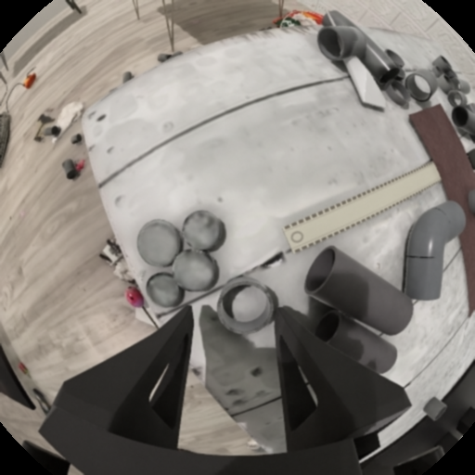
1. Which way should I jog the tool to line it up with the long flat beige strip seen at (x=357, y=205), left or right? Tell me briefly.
From what I can see, right.
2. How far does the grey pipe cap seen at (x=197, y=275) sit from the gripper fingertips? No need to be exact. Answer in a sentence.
Distance is 3 centimeters.
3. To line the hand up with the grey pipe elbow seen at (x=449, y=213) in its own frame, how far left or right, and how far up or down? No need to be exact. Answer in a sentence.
Shift 15 centimeters right and 6 centimeters up.
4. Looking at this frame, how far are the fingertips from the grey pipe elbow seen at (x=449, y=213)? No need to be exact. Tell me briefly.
16 centimeters.
